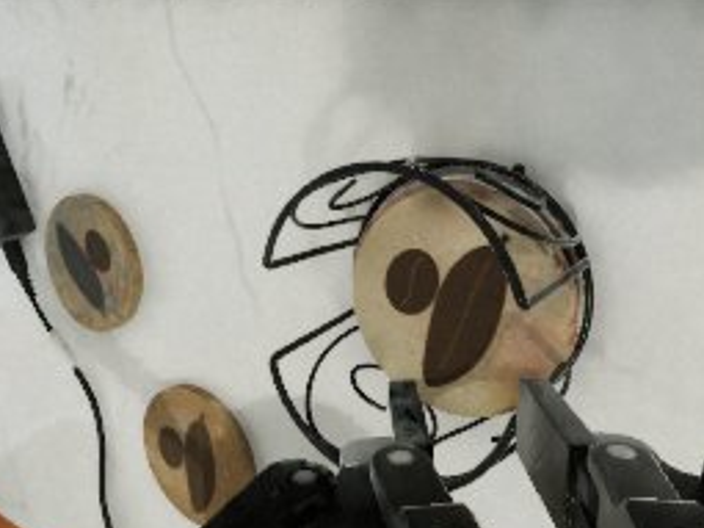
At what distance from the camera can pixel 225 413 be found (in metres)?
0.398

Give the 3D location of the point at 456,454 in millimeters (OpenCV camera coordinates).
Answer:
(51, 94, 315)

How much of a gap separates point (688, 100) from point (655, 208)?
0.040 metres

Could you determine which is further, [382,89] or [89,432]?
[89,432]

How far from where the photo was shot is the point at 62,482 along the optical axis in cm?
54.3

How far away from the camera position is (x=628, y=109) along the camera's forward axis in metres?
0.243

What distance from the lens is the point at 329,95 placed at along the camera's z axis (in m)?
0.315

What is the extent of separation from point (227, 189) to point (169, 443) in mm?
183

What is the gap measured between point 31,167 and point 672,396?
44.2 centimetres

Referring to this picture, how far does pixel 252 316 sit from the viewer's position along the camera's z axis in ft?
1.230

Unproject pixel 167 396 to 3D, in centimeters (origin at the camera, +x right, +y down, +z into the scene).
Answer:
(-12.4, 8.8, 42.1)

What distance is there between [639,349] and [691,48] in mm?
114

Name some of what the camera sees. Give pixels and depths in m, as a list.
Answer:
- coaster holder (550, 203): 0.257 m
- brown coaster (194, 438): 0.413 m

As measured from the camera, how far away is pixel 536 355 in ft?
0.822

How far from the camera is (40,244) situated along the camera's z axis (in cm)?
48.7

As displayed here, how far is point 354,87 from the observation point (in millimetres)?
306
